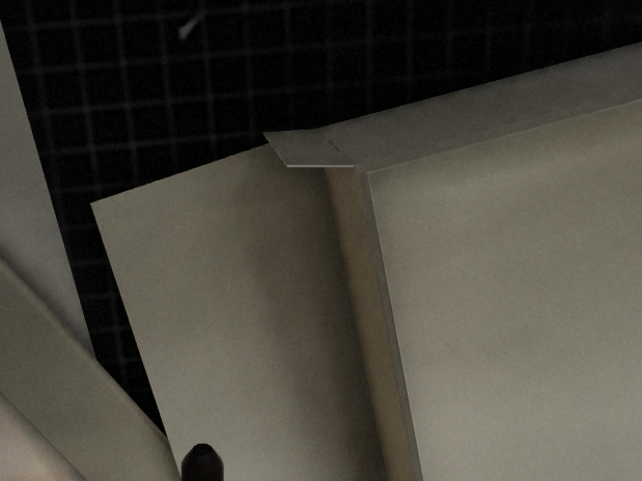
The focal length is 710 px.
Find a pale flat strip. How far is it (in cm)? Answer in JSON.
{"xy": [141, 474], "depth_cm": 20.1}
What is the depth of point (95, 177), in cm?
17.9
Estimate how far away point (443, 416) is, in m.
0.210
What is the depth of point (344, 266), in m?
0.192
